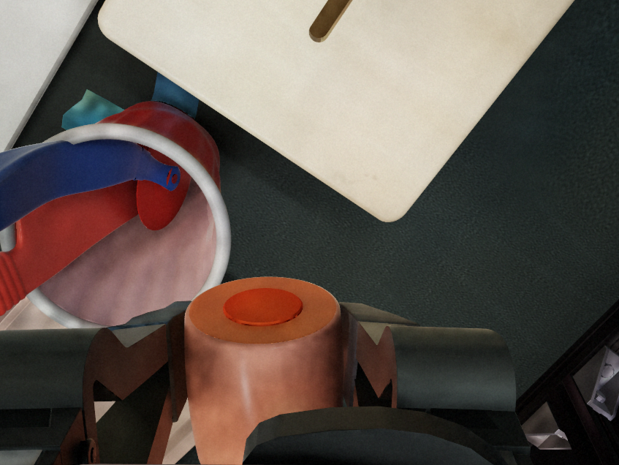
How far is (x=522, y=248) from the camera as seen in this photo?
0.47 m

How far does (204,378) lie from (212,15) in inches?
7.02

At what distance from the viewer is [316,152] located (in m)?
0.33

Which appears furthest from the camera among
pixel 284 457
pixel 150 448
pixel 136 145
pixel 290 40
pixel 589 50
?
pixel 589 50

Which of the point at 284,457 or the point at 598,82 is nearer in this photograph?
the point at 284,457

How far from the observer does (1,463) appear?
0.377 feet

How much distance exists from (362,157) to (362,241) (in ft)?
0.47

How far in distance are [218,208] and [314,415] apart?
245mm

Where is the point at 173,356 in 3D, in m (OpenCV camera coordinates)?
(-0.031, 0.029, 0.183)

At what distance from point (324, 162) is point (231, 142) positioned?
12.7cm

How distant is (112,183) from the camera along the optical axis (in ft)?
1.18

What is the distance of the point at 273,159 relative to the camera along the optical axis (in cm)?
45.3

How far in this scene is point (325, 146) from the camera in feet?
1.09

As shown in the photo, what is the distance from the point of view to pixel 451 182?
0.46 metres

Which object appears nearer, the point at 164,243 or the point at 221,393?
the point at 221,393

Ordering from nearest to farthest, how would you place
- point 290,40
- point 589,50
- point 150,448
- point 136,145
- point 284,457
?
point 284,457
point 150,448
point 290,40
point 136,145
point 589,50

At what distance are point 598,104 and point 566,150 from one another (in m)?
0.03

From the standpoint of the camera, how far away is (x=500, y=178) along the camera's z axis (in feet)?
1.50

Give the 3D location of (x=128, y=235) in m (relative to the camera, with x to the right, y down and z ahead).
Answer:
(-0.098, 0.002, 0.432)

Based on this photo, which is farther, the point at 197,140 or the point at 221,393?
the point at 197,140

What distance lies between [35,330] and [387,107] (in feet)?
0.70

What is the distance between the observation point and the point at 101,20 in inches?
12.32

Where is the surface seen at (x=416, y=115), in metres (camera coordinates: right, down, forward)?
(0.044, -0.048, 0.326)
